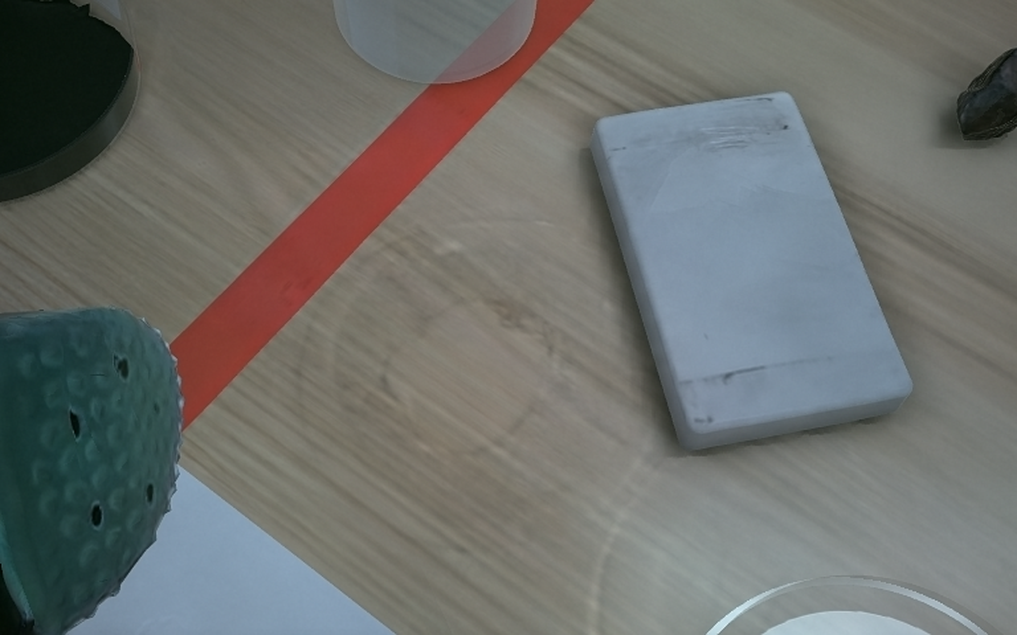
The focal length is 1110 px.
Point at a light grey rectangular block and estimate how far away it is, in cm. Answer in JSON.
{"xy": [698, 176], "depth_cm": 31.5}
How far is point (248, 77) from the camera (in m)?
0.34
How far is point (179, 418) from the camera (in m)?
0.11
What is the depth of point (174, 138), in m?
0.33
